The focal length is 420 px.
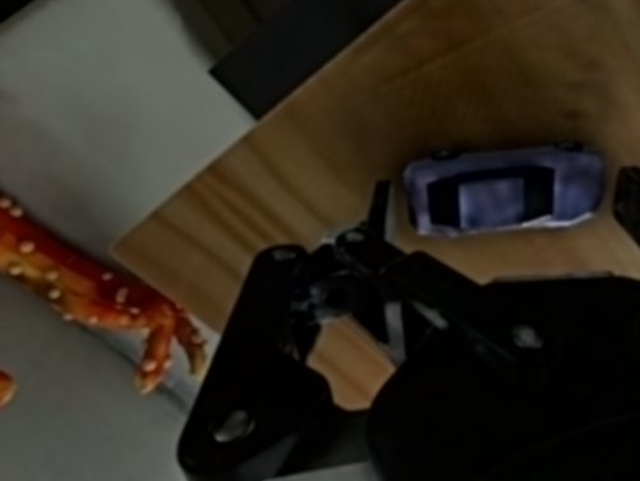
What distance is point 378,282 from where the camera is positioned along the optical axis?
10.1cm

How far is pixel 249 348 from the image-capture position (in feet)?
0.298

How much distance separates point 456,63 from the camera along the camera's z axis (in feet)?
0.430

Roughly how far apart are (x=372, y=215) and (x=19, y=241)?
2.999ft

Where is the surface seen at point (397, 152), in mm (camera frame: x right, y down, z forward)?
(31, -35, 154)

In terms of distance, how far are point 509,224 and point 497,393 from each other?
0.276ft

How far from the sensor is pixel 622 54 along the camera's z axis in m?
0.116

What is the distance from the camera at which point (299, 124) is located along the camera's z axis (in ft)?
0.512

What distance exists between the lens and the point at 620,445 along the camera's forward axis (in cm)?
3.6

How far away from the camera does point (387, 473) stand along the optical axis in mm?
68

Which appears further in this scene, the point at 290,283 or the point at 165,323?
the point at 165,323

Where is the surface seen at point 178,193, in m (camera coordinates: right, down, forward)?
(-0.051, -0.022, 0.182)

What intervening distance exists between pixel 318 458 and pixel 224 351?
27 millimetres

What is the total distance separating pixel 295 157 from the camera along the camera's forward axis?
0.537 ft
